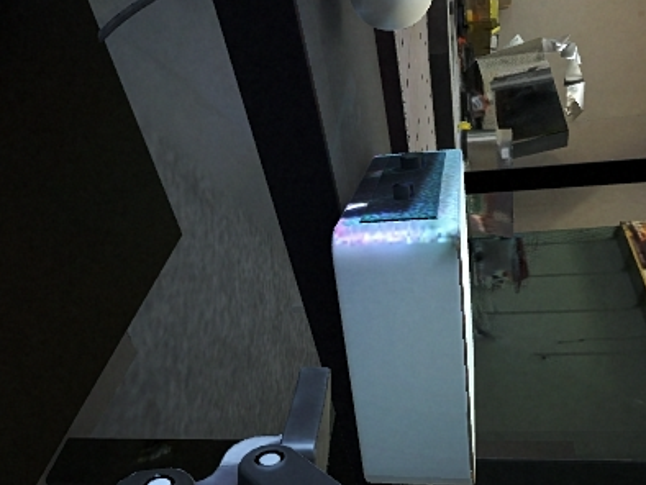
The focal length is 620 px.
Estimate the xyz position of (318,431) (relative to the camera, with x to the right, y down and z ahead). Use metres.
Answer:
(-0.001, 0.039, 0.127)

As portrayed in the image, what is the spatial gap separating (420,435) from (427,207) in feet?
0.280

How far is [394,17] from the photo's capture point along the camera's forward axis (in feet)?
0.724

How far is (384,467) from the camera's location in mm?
239

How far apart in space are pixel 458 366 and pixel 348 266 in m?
0.053

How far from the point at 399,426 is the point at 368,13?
0.494 feet

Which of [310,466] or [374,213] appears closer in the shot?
[310,466]

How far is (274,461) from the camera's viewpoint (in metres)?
0.111

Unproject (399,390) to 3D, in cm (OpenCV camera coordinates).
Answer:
(2.8, 5.4, 22.4)

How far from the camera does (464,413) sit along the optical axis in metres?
0.221

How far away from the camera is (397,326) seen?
0.215 m

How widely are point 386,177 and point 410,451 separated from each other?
0.111 m

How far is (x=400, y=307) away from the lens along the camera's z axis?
212 mm

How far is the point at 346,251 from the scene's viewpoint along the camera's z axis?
21.0 cm

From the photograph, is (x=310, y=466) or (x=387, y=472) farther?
(x=387, y=472)

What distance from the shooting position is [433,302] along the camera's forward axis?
0.208m

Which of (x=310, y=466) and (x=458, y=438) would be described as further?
(x=458, y=438)
